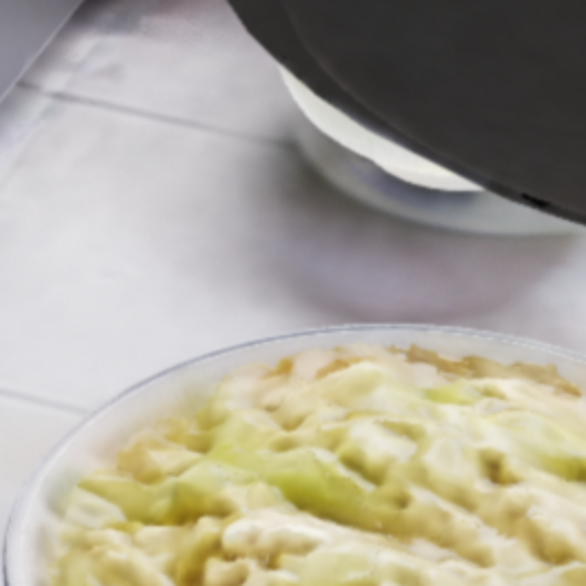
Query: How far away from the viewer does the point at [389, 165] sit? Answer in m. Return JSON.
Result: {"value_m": 1.40}
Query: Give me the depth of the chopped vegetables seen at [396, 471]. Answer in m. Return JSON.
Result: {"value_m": 1.22}
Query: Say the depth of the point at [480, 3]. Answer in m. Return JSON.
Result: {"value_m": 0.47}
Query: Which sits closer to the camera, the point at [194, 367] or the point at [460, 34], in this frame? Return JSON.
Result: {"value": "point at [460, 34]"}
